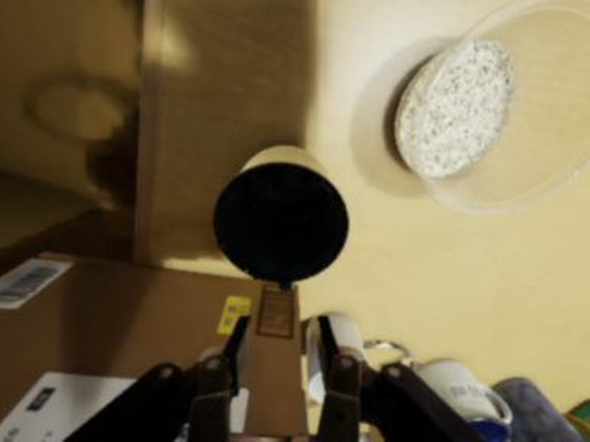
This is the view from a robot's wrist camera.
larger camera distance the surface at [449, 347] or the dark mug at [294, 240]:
The surface at [449, 347].
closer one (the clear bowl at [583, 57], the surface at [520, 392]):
The clear bowl at [583, 57].
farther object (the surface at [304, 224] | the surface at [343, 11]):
The surface at [304, 224].
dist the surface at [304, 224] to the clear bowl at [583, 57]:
9.5 inches.
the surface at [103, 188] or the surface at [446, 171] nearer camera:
The surface at [446, 171].
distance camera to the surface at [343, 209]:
6.8 inches.
